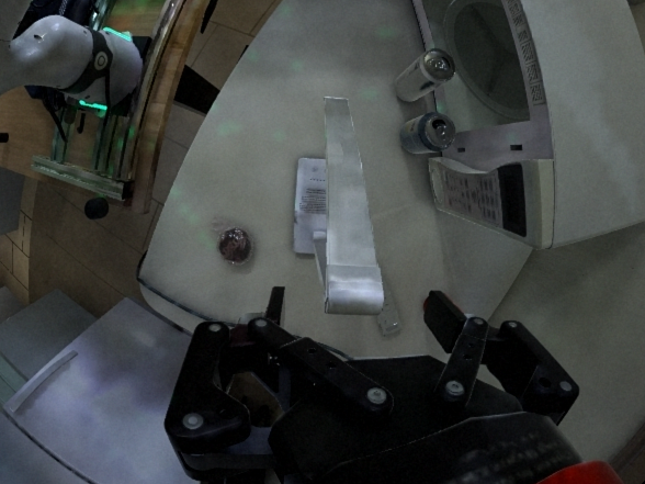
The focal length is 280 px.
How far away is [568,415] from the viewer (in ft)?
0.99

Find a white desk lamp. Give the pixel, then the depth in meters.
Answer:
(340, 235), 0.197 meters

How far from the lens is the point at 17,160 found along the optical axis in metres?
0.46

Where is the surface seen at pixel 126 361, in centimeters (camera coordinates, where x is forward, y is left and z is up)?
(94.0, 83.5, -52.0)

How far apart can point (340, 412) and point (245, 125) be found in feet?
1.70

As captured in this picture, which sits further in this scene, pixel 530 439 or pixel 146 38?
pixel 146 38

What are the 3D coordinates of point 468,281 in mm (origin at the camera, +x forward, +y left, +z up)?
(595, -340, -92)

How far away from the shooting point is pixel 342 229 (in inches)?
7.88

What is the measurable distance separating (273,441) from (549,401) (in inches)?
3.69

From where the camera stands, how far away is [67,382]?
25.57 inches

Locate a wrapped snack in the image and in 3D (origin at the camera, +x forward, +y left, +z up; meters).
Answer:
(230, 250), at (0.509, 0.170, -0.017)

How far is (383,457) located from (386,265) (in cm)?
54.9

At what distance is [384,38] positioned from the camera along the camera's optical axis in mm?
454

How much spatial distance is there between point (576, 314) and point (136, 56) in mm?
997

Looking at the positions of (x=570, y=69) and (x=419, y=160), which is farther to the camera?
(x=419, y=160)

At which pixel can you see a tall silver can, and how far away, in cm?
[414,85], 39.7 cm

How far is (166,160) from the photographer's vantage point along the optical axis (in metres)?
1.19

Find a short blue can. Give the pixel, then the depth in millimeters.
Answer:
(425, 135), 398 millimeters

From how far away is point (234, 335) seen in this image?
0.11m

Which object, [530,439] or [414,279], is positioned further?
[414,279]

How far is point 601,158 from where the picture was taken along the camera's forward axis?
0.729 ft
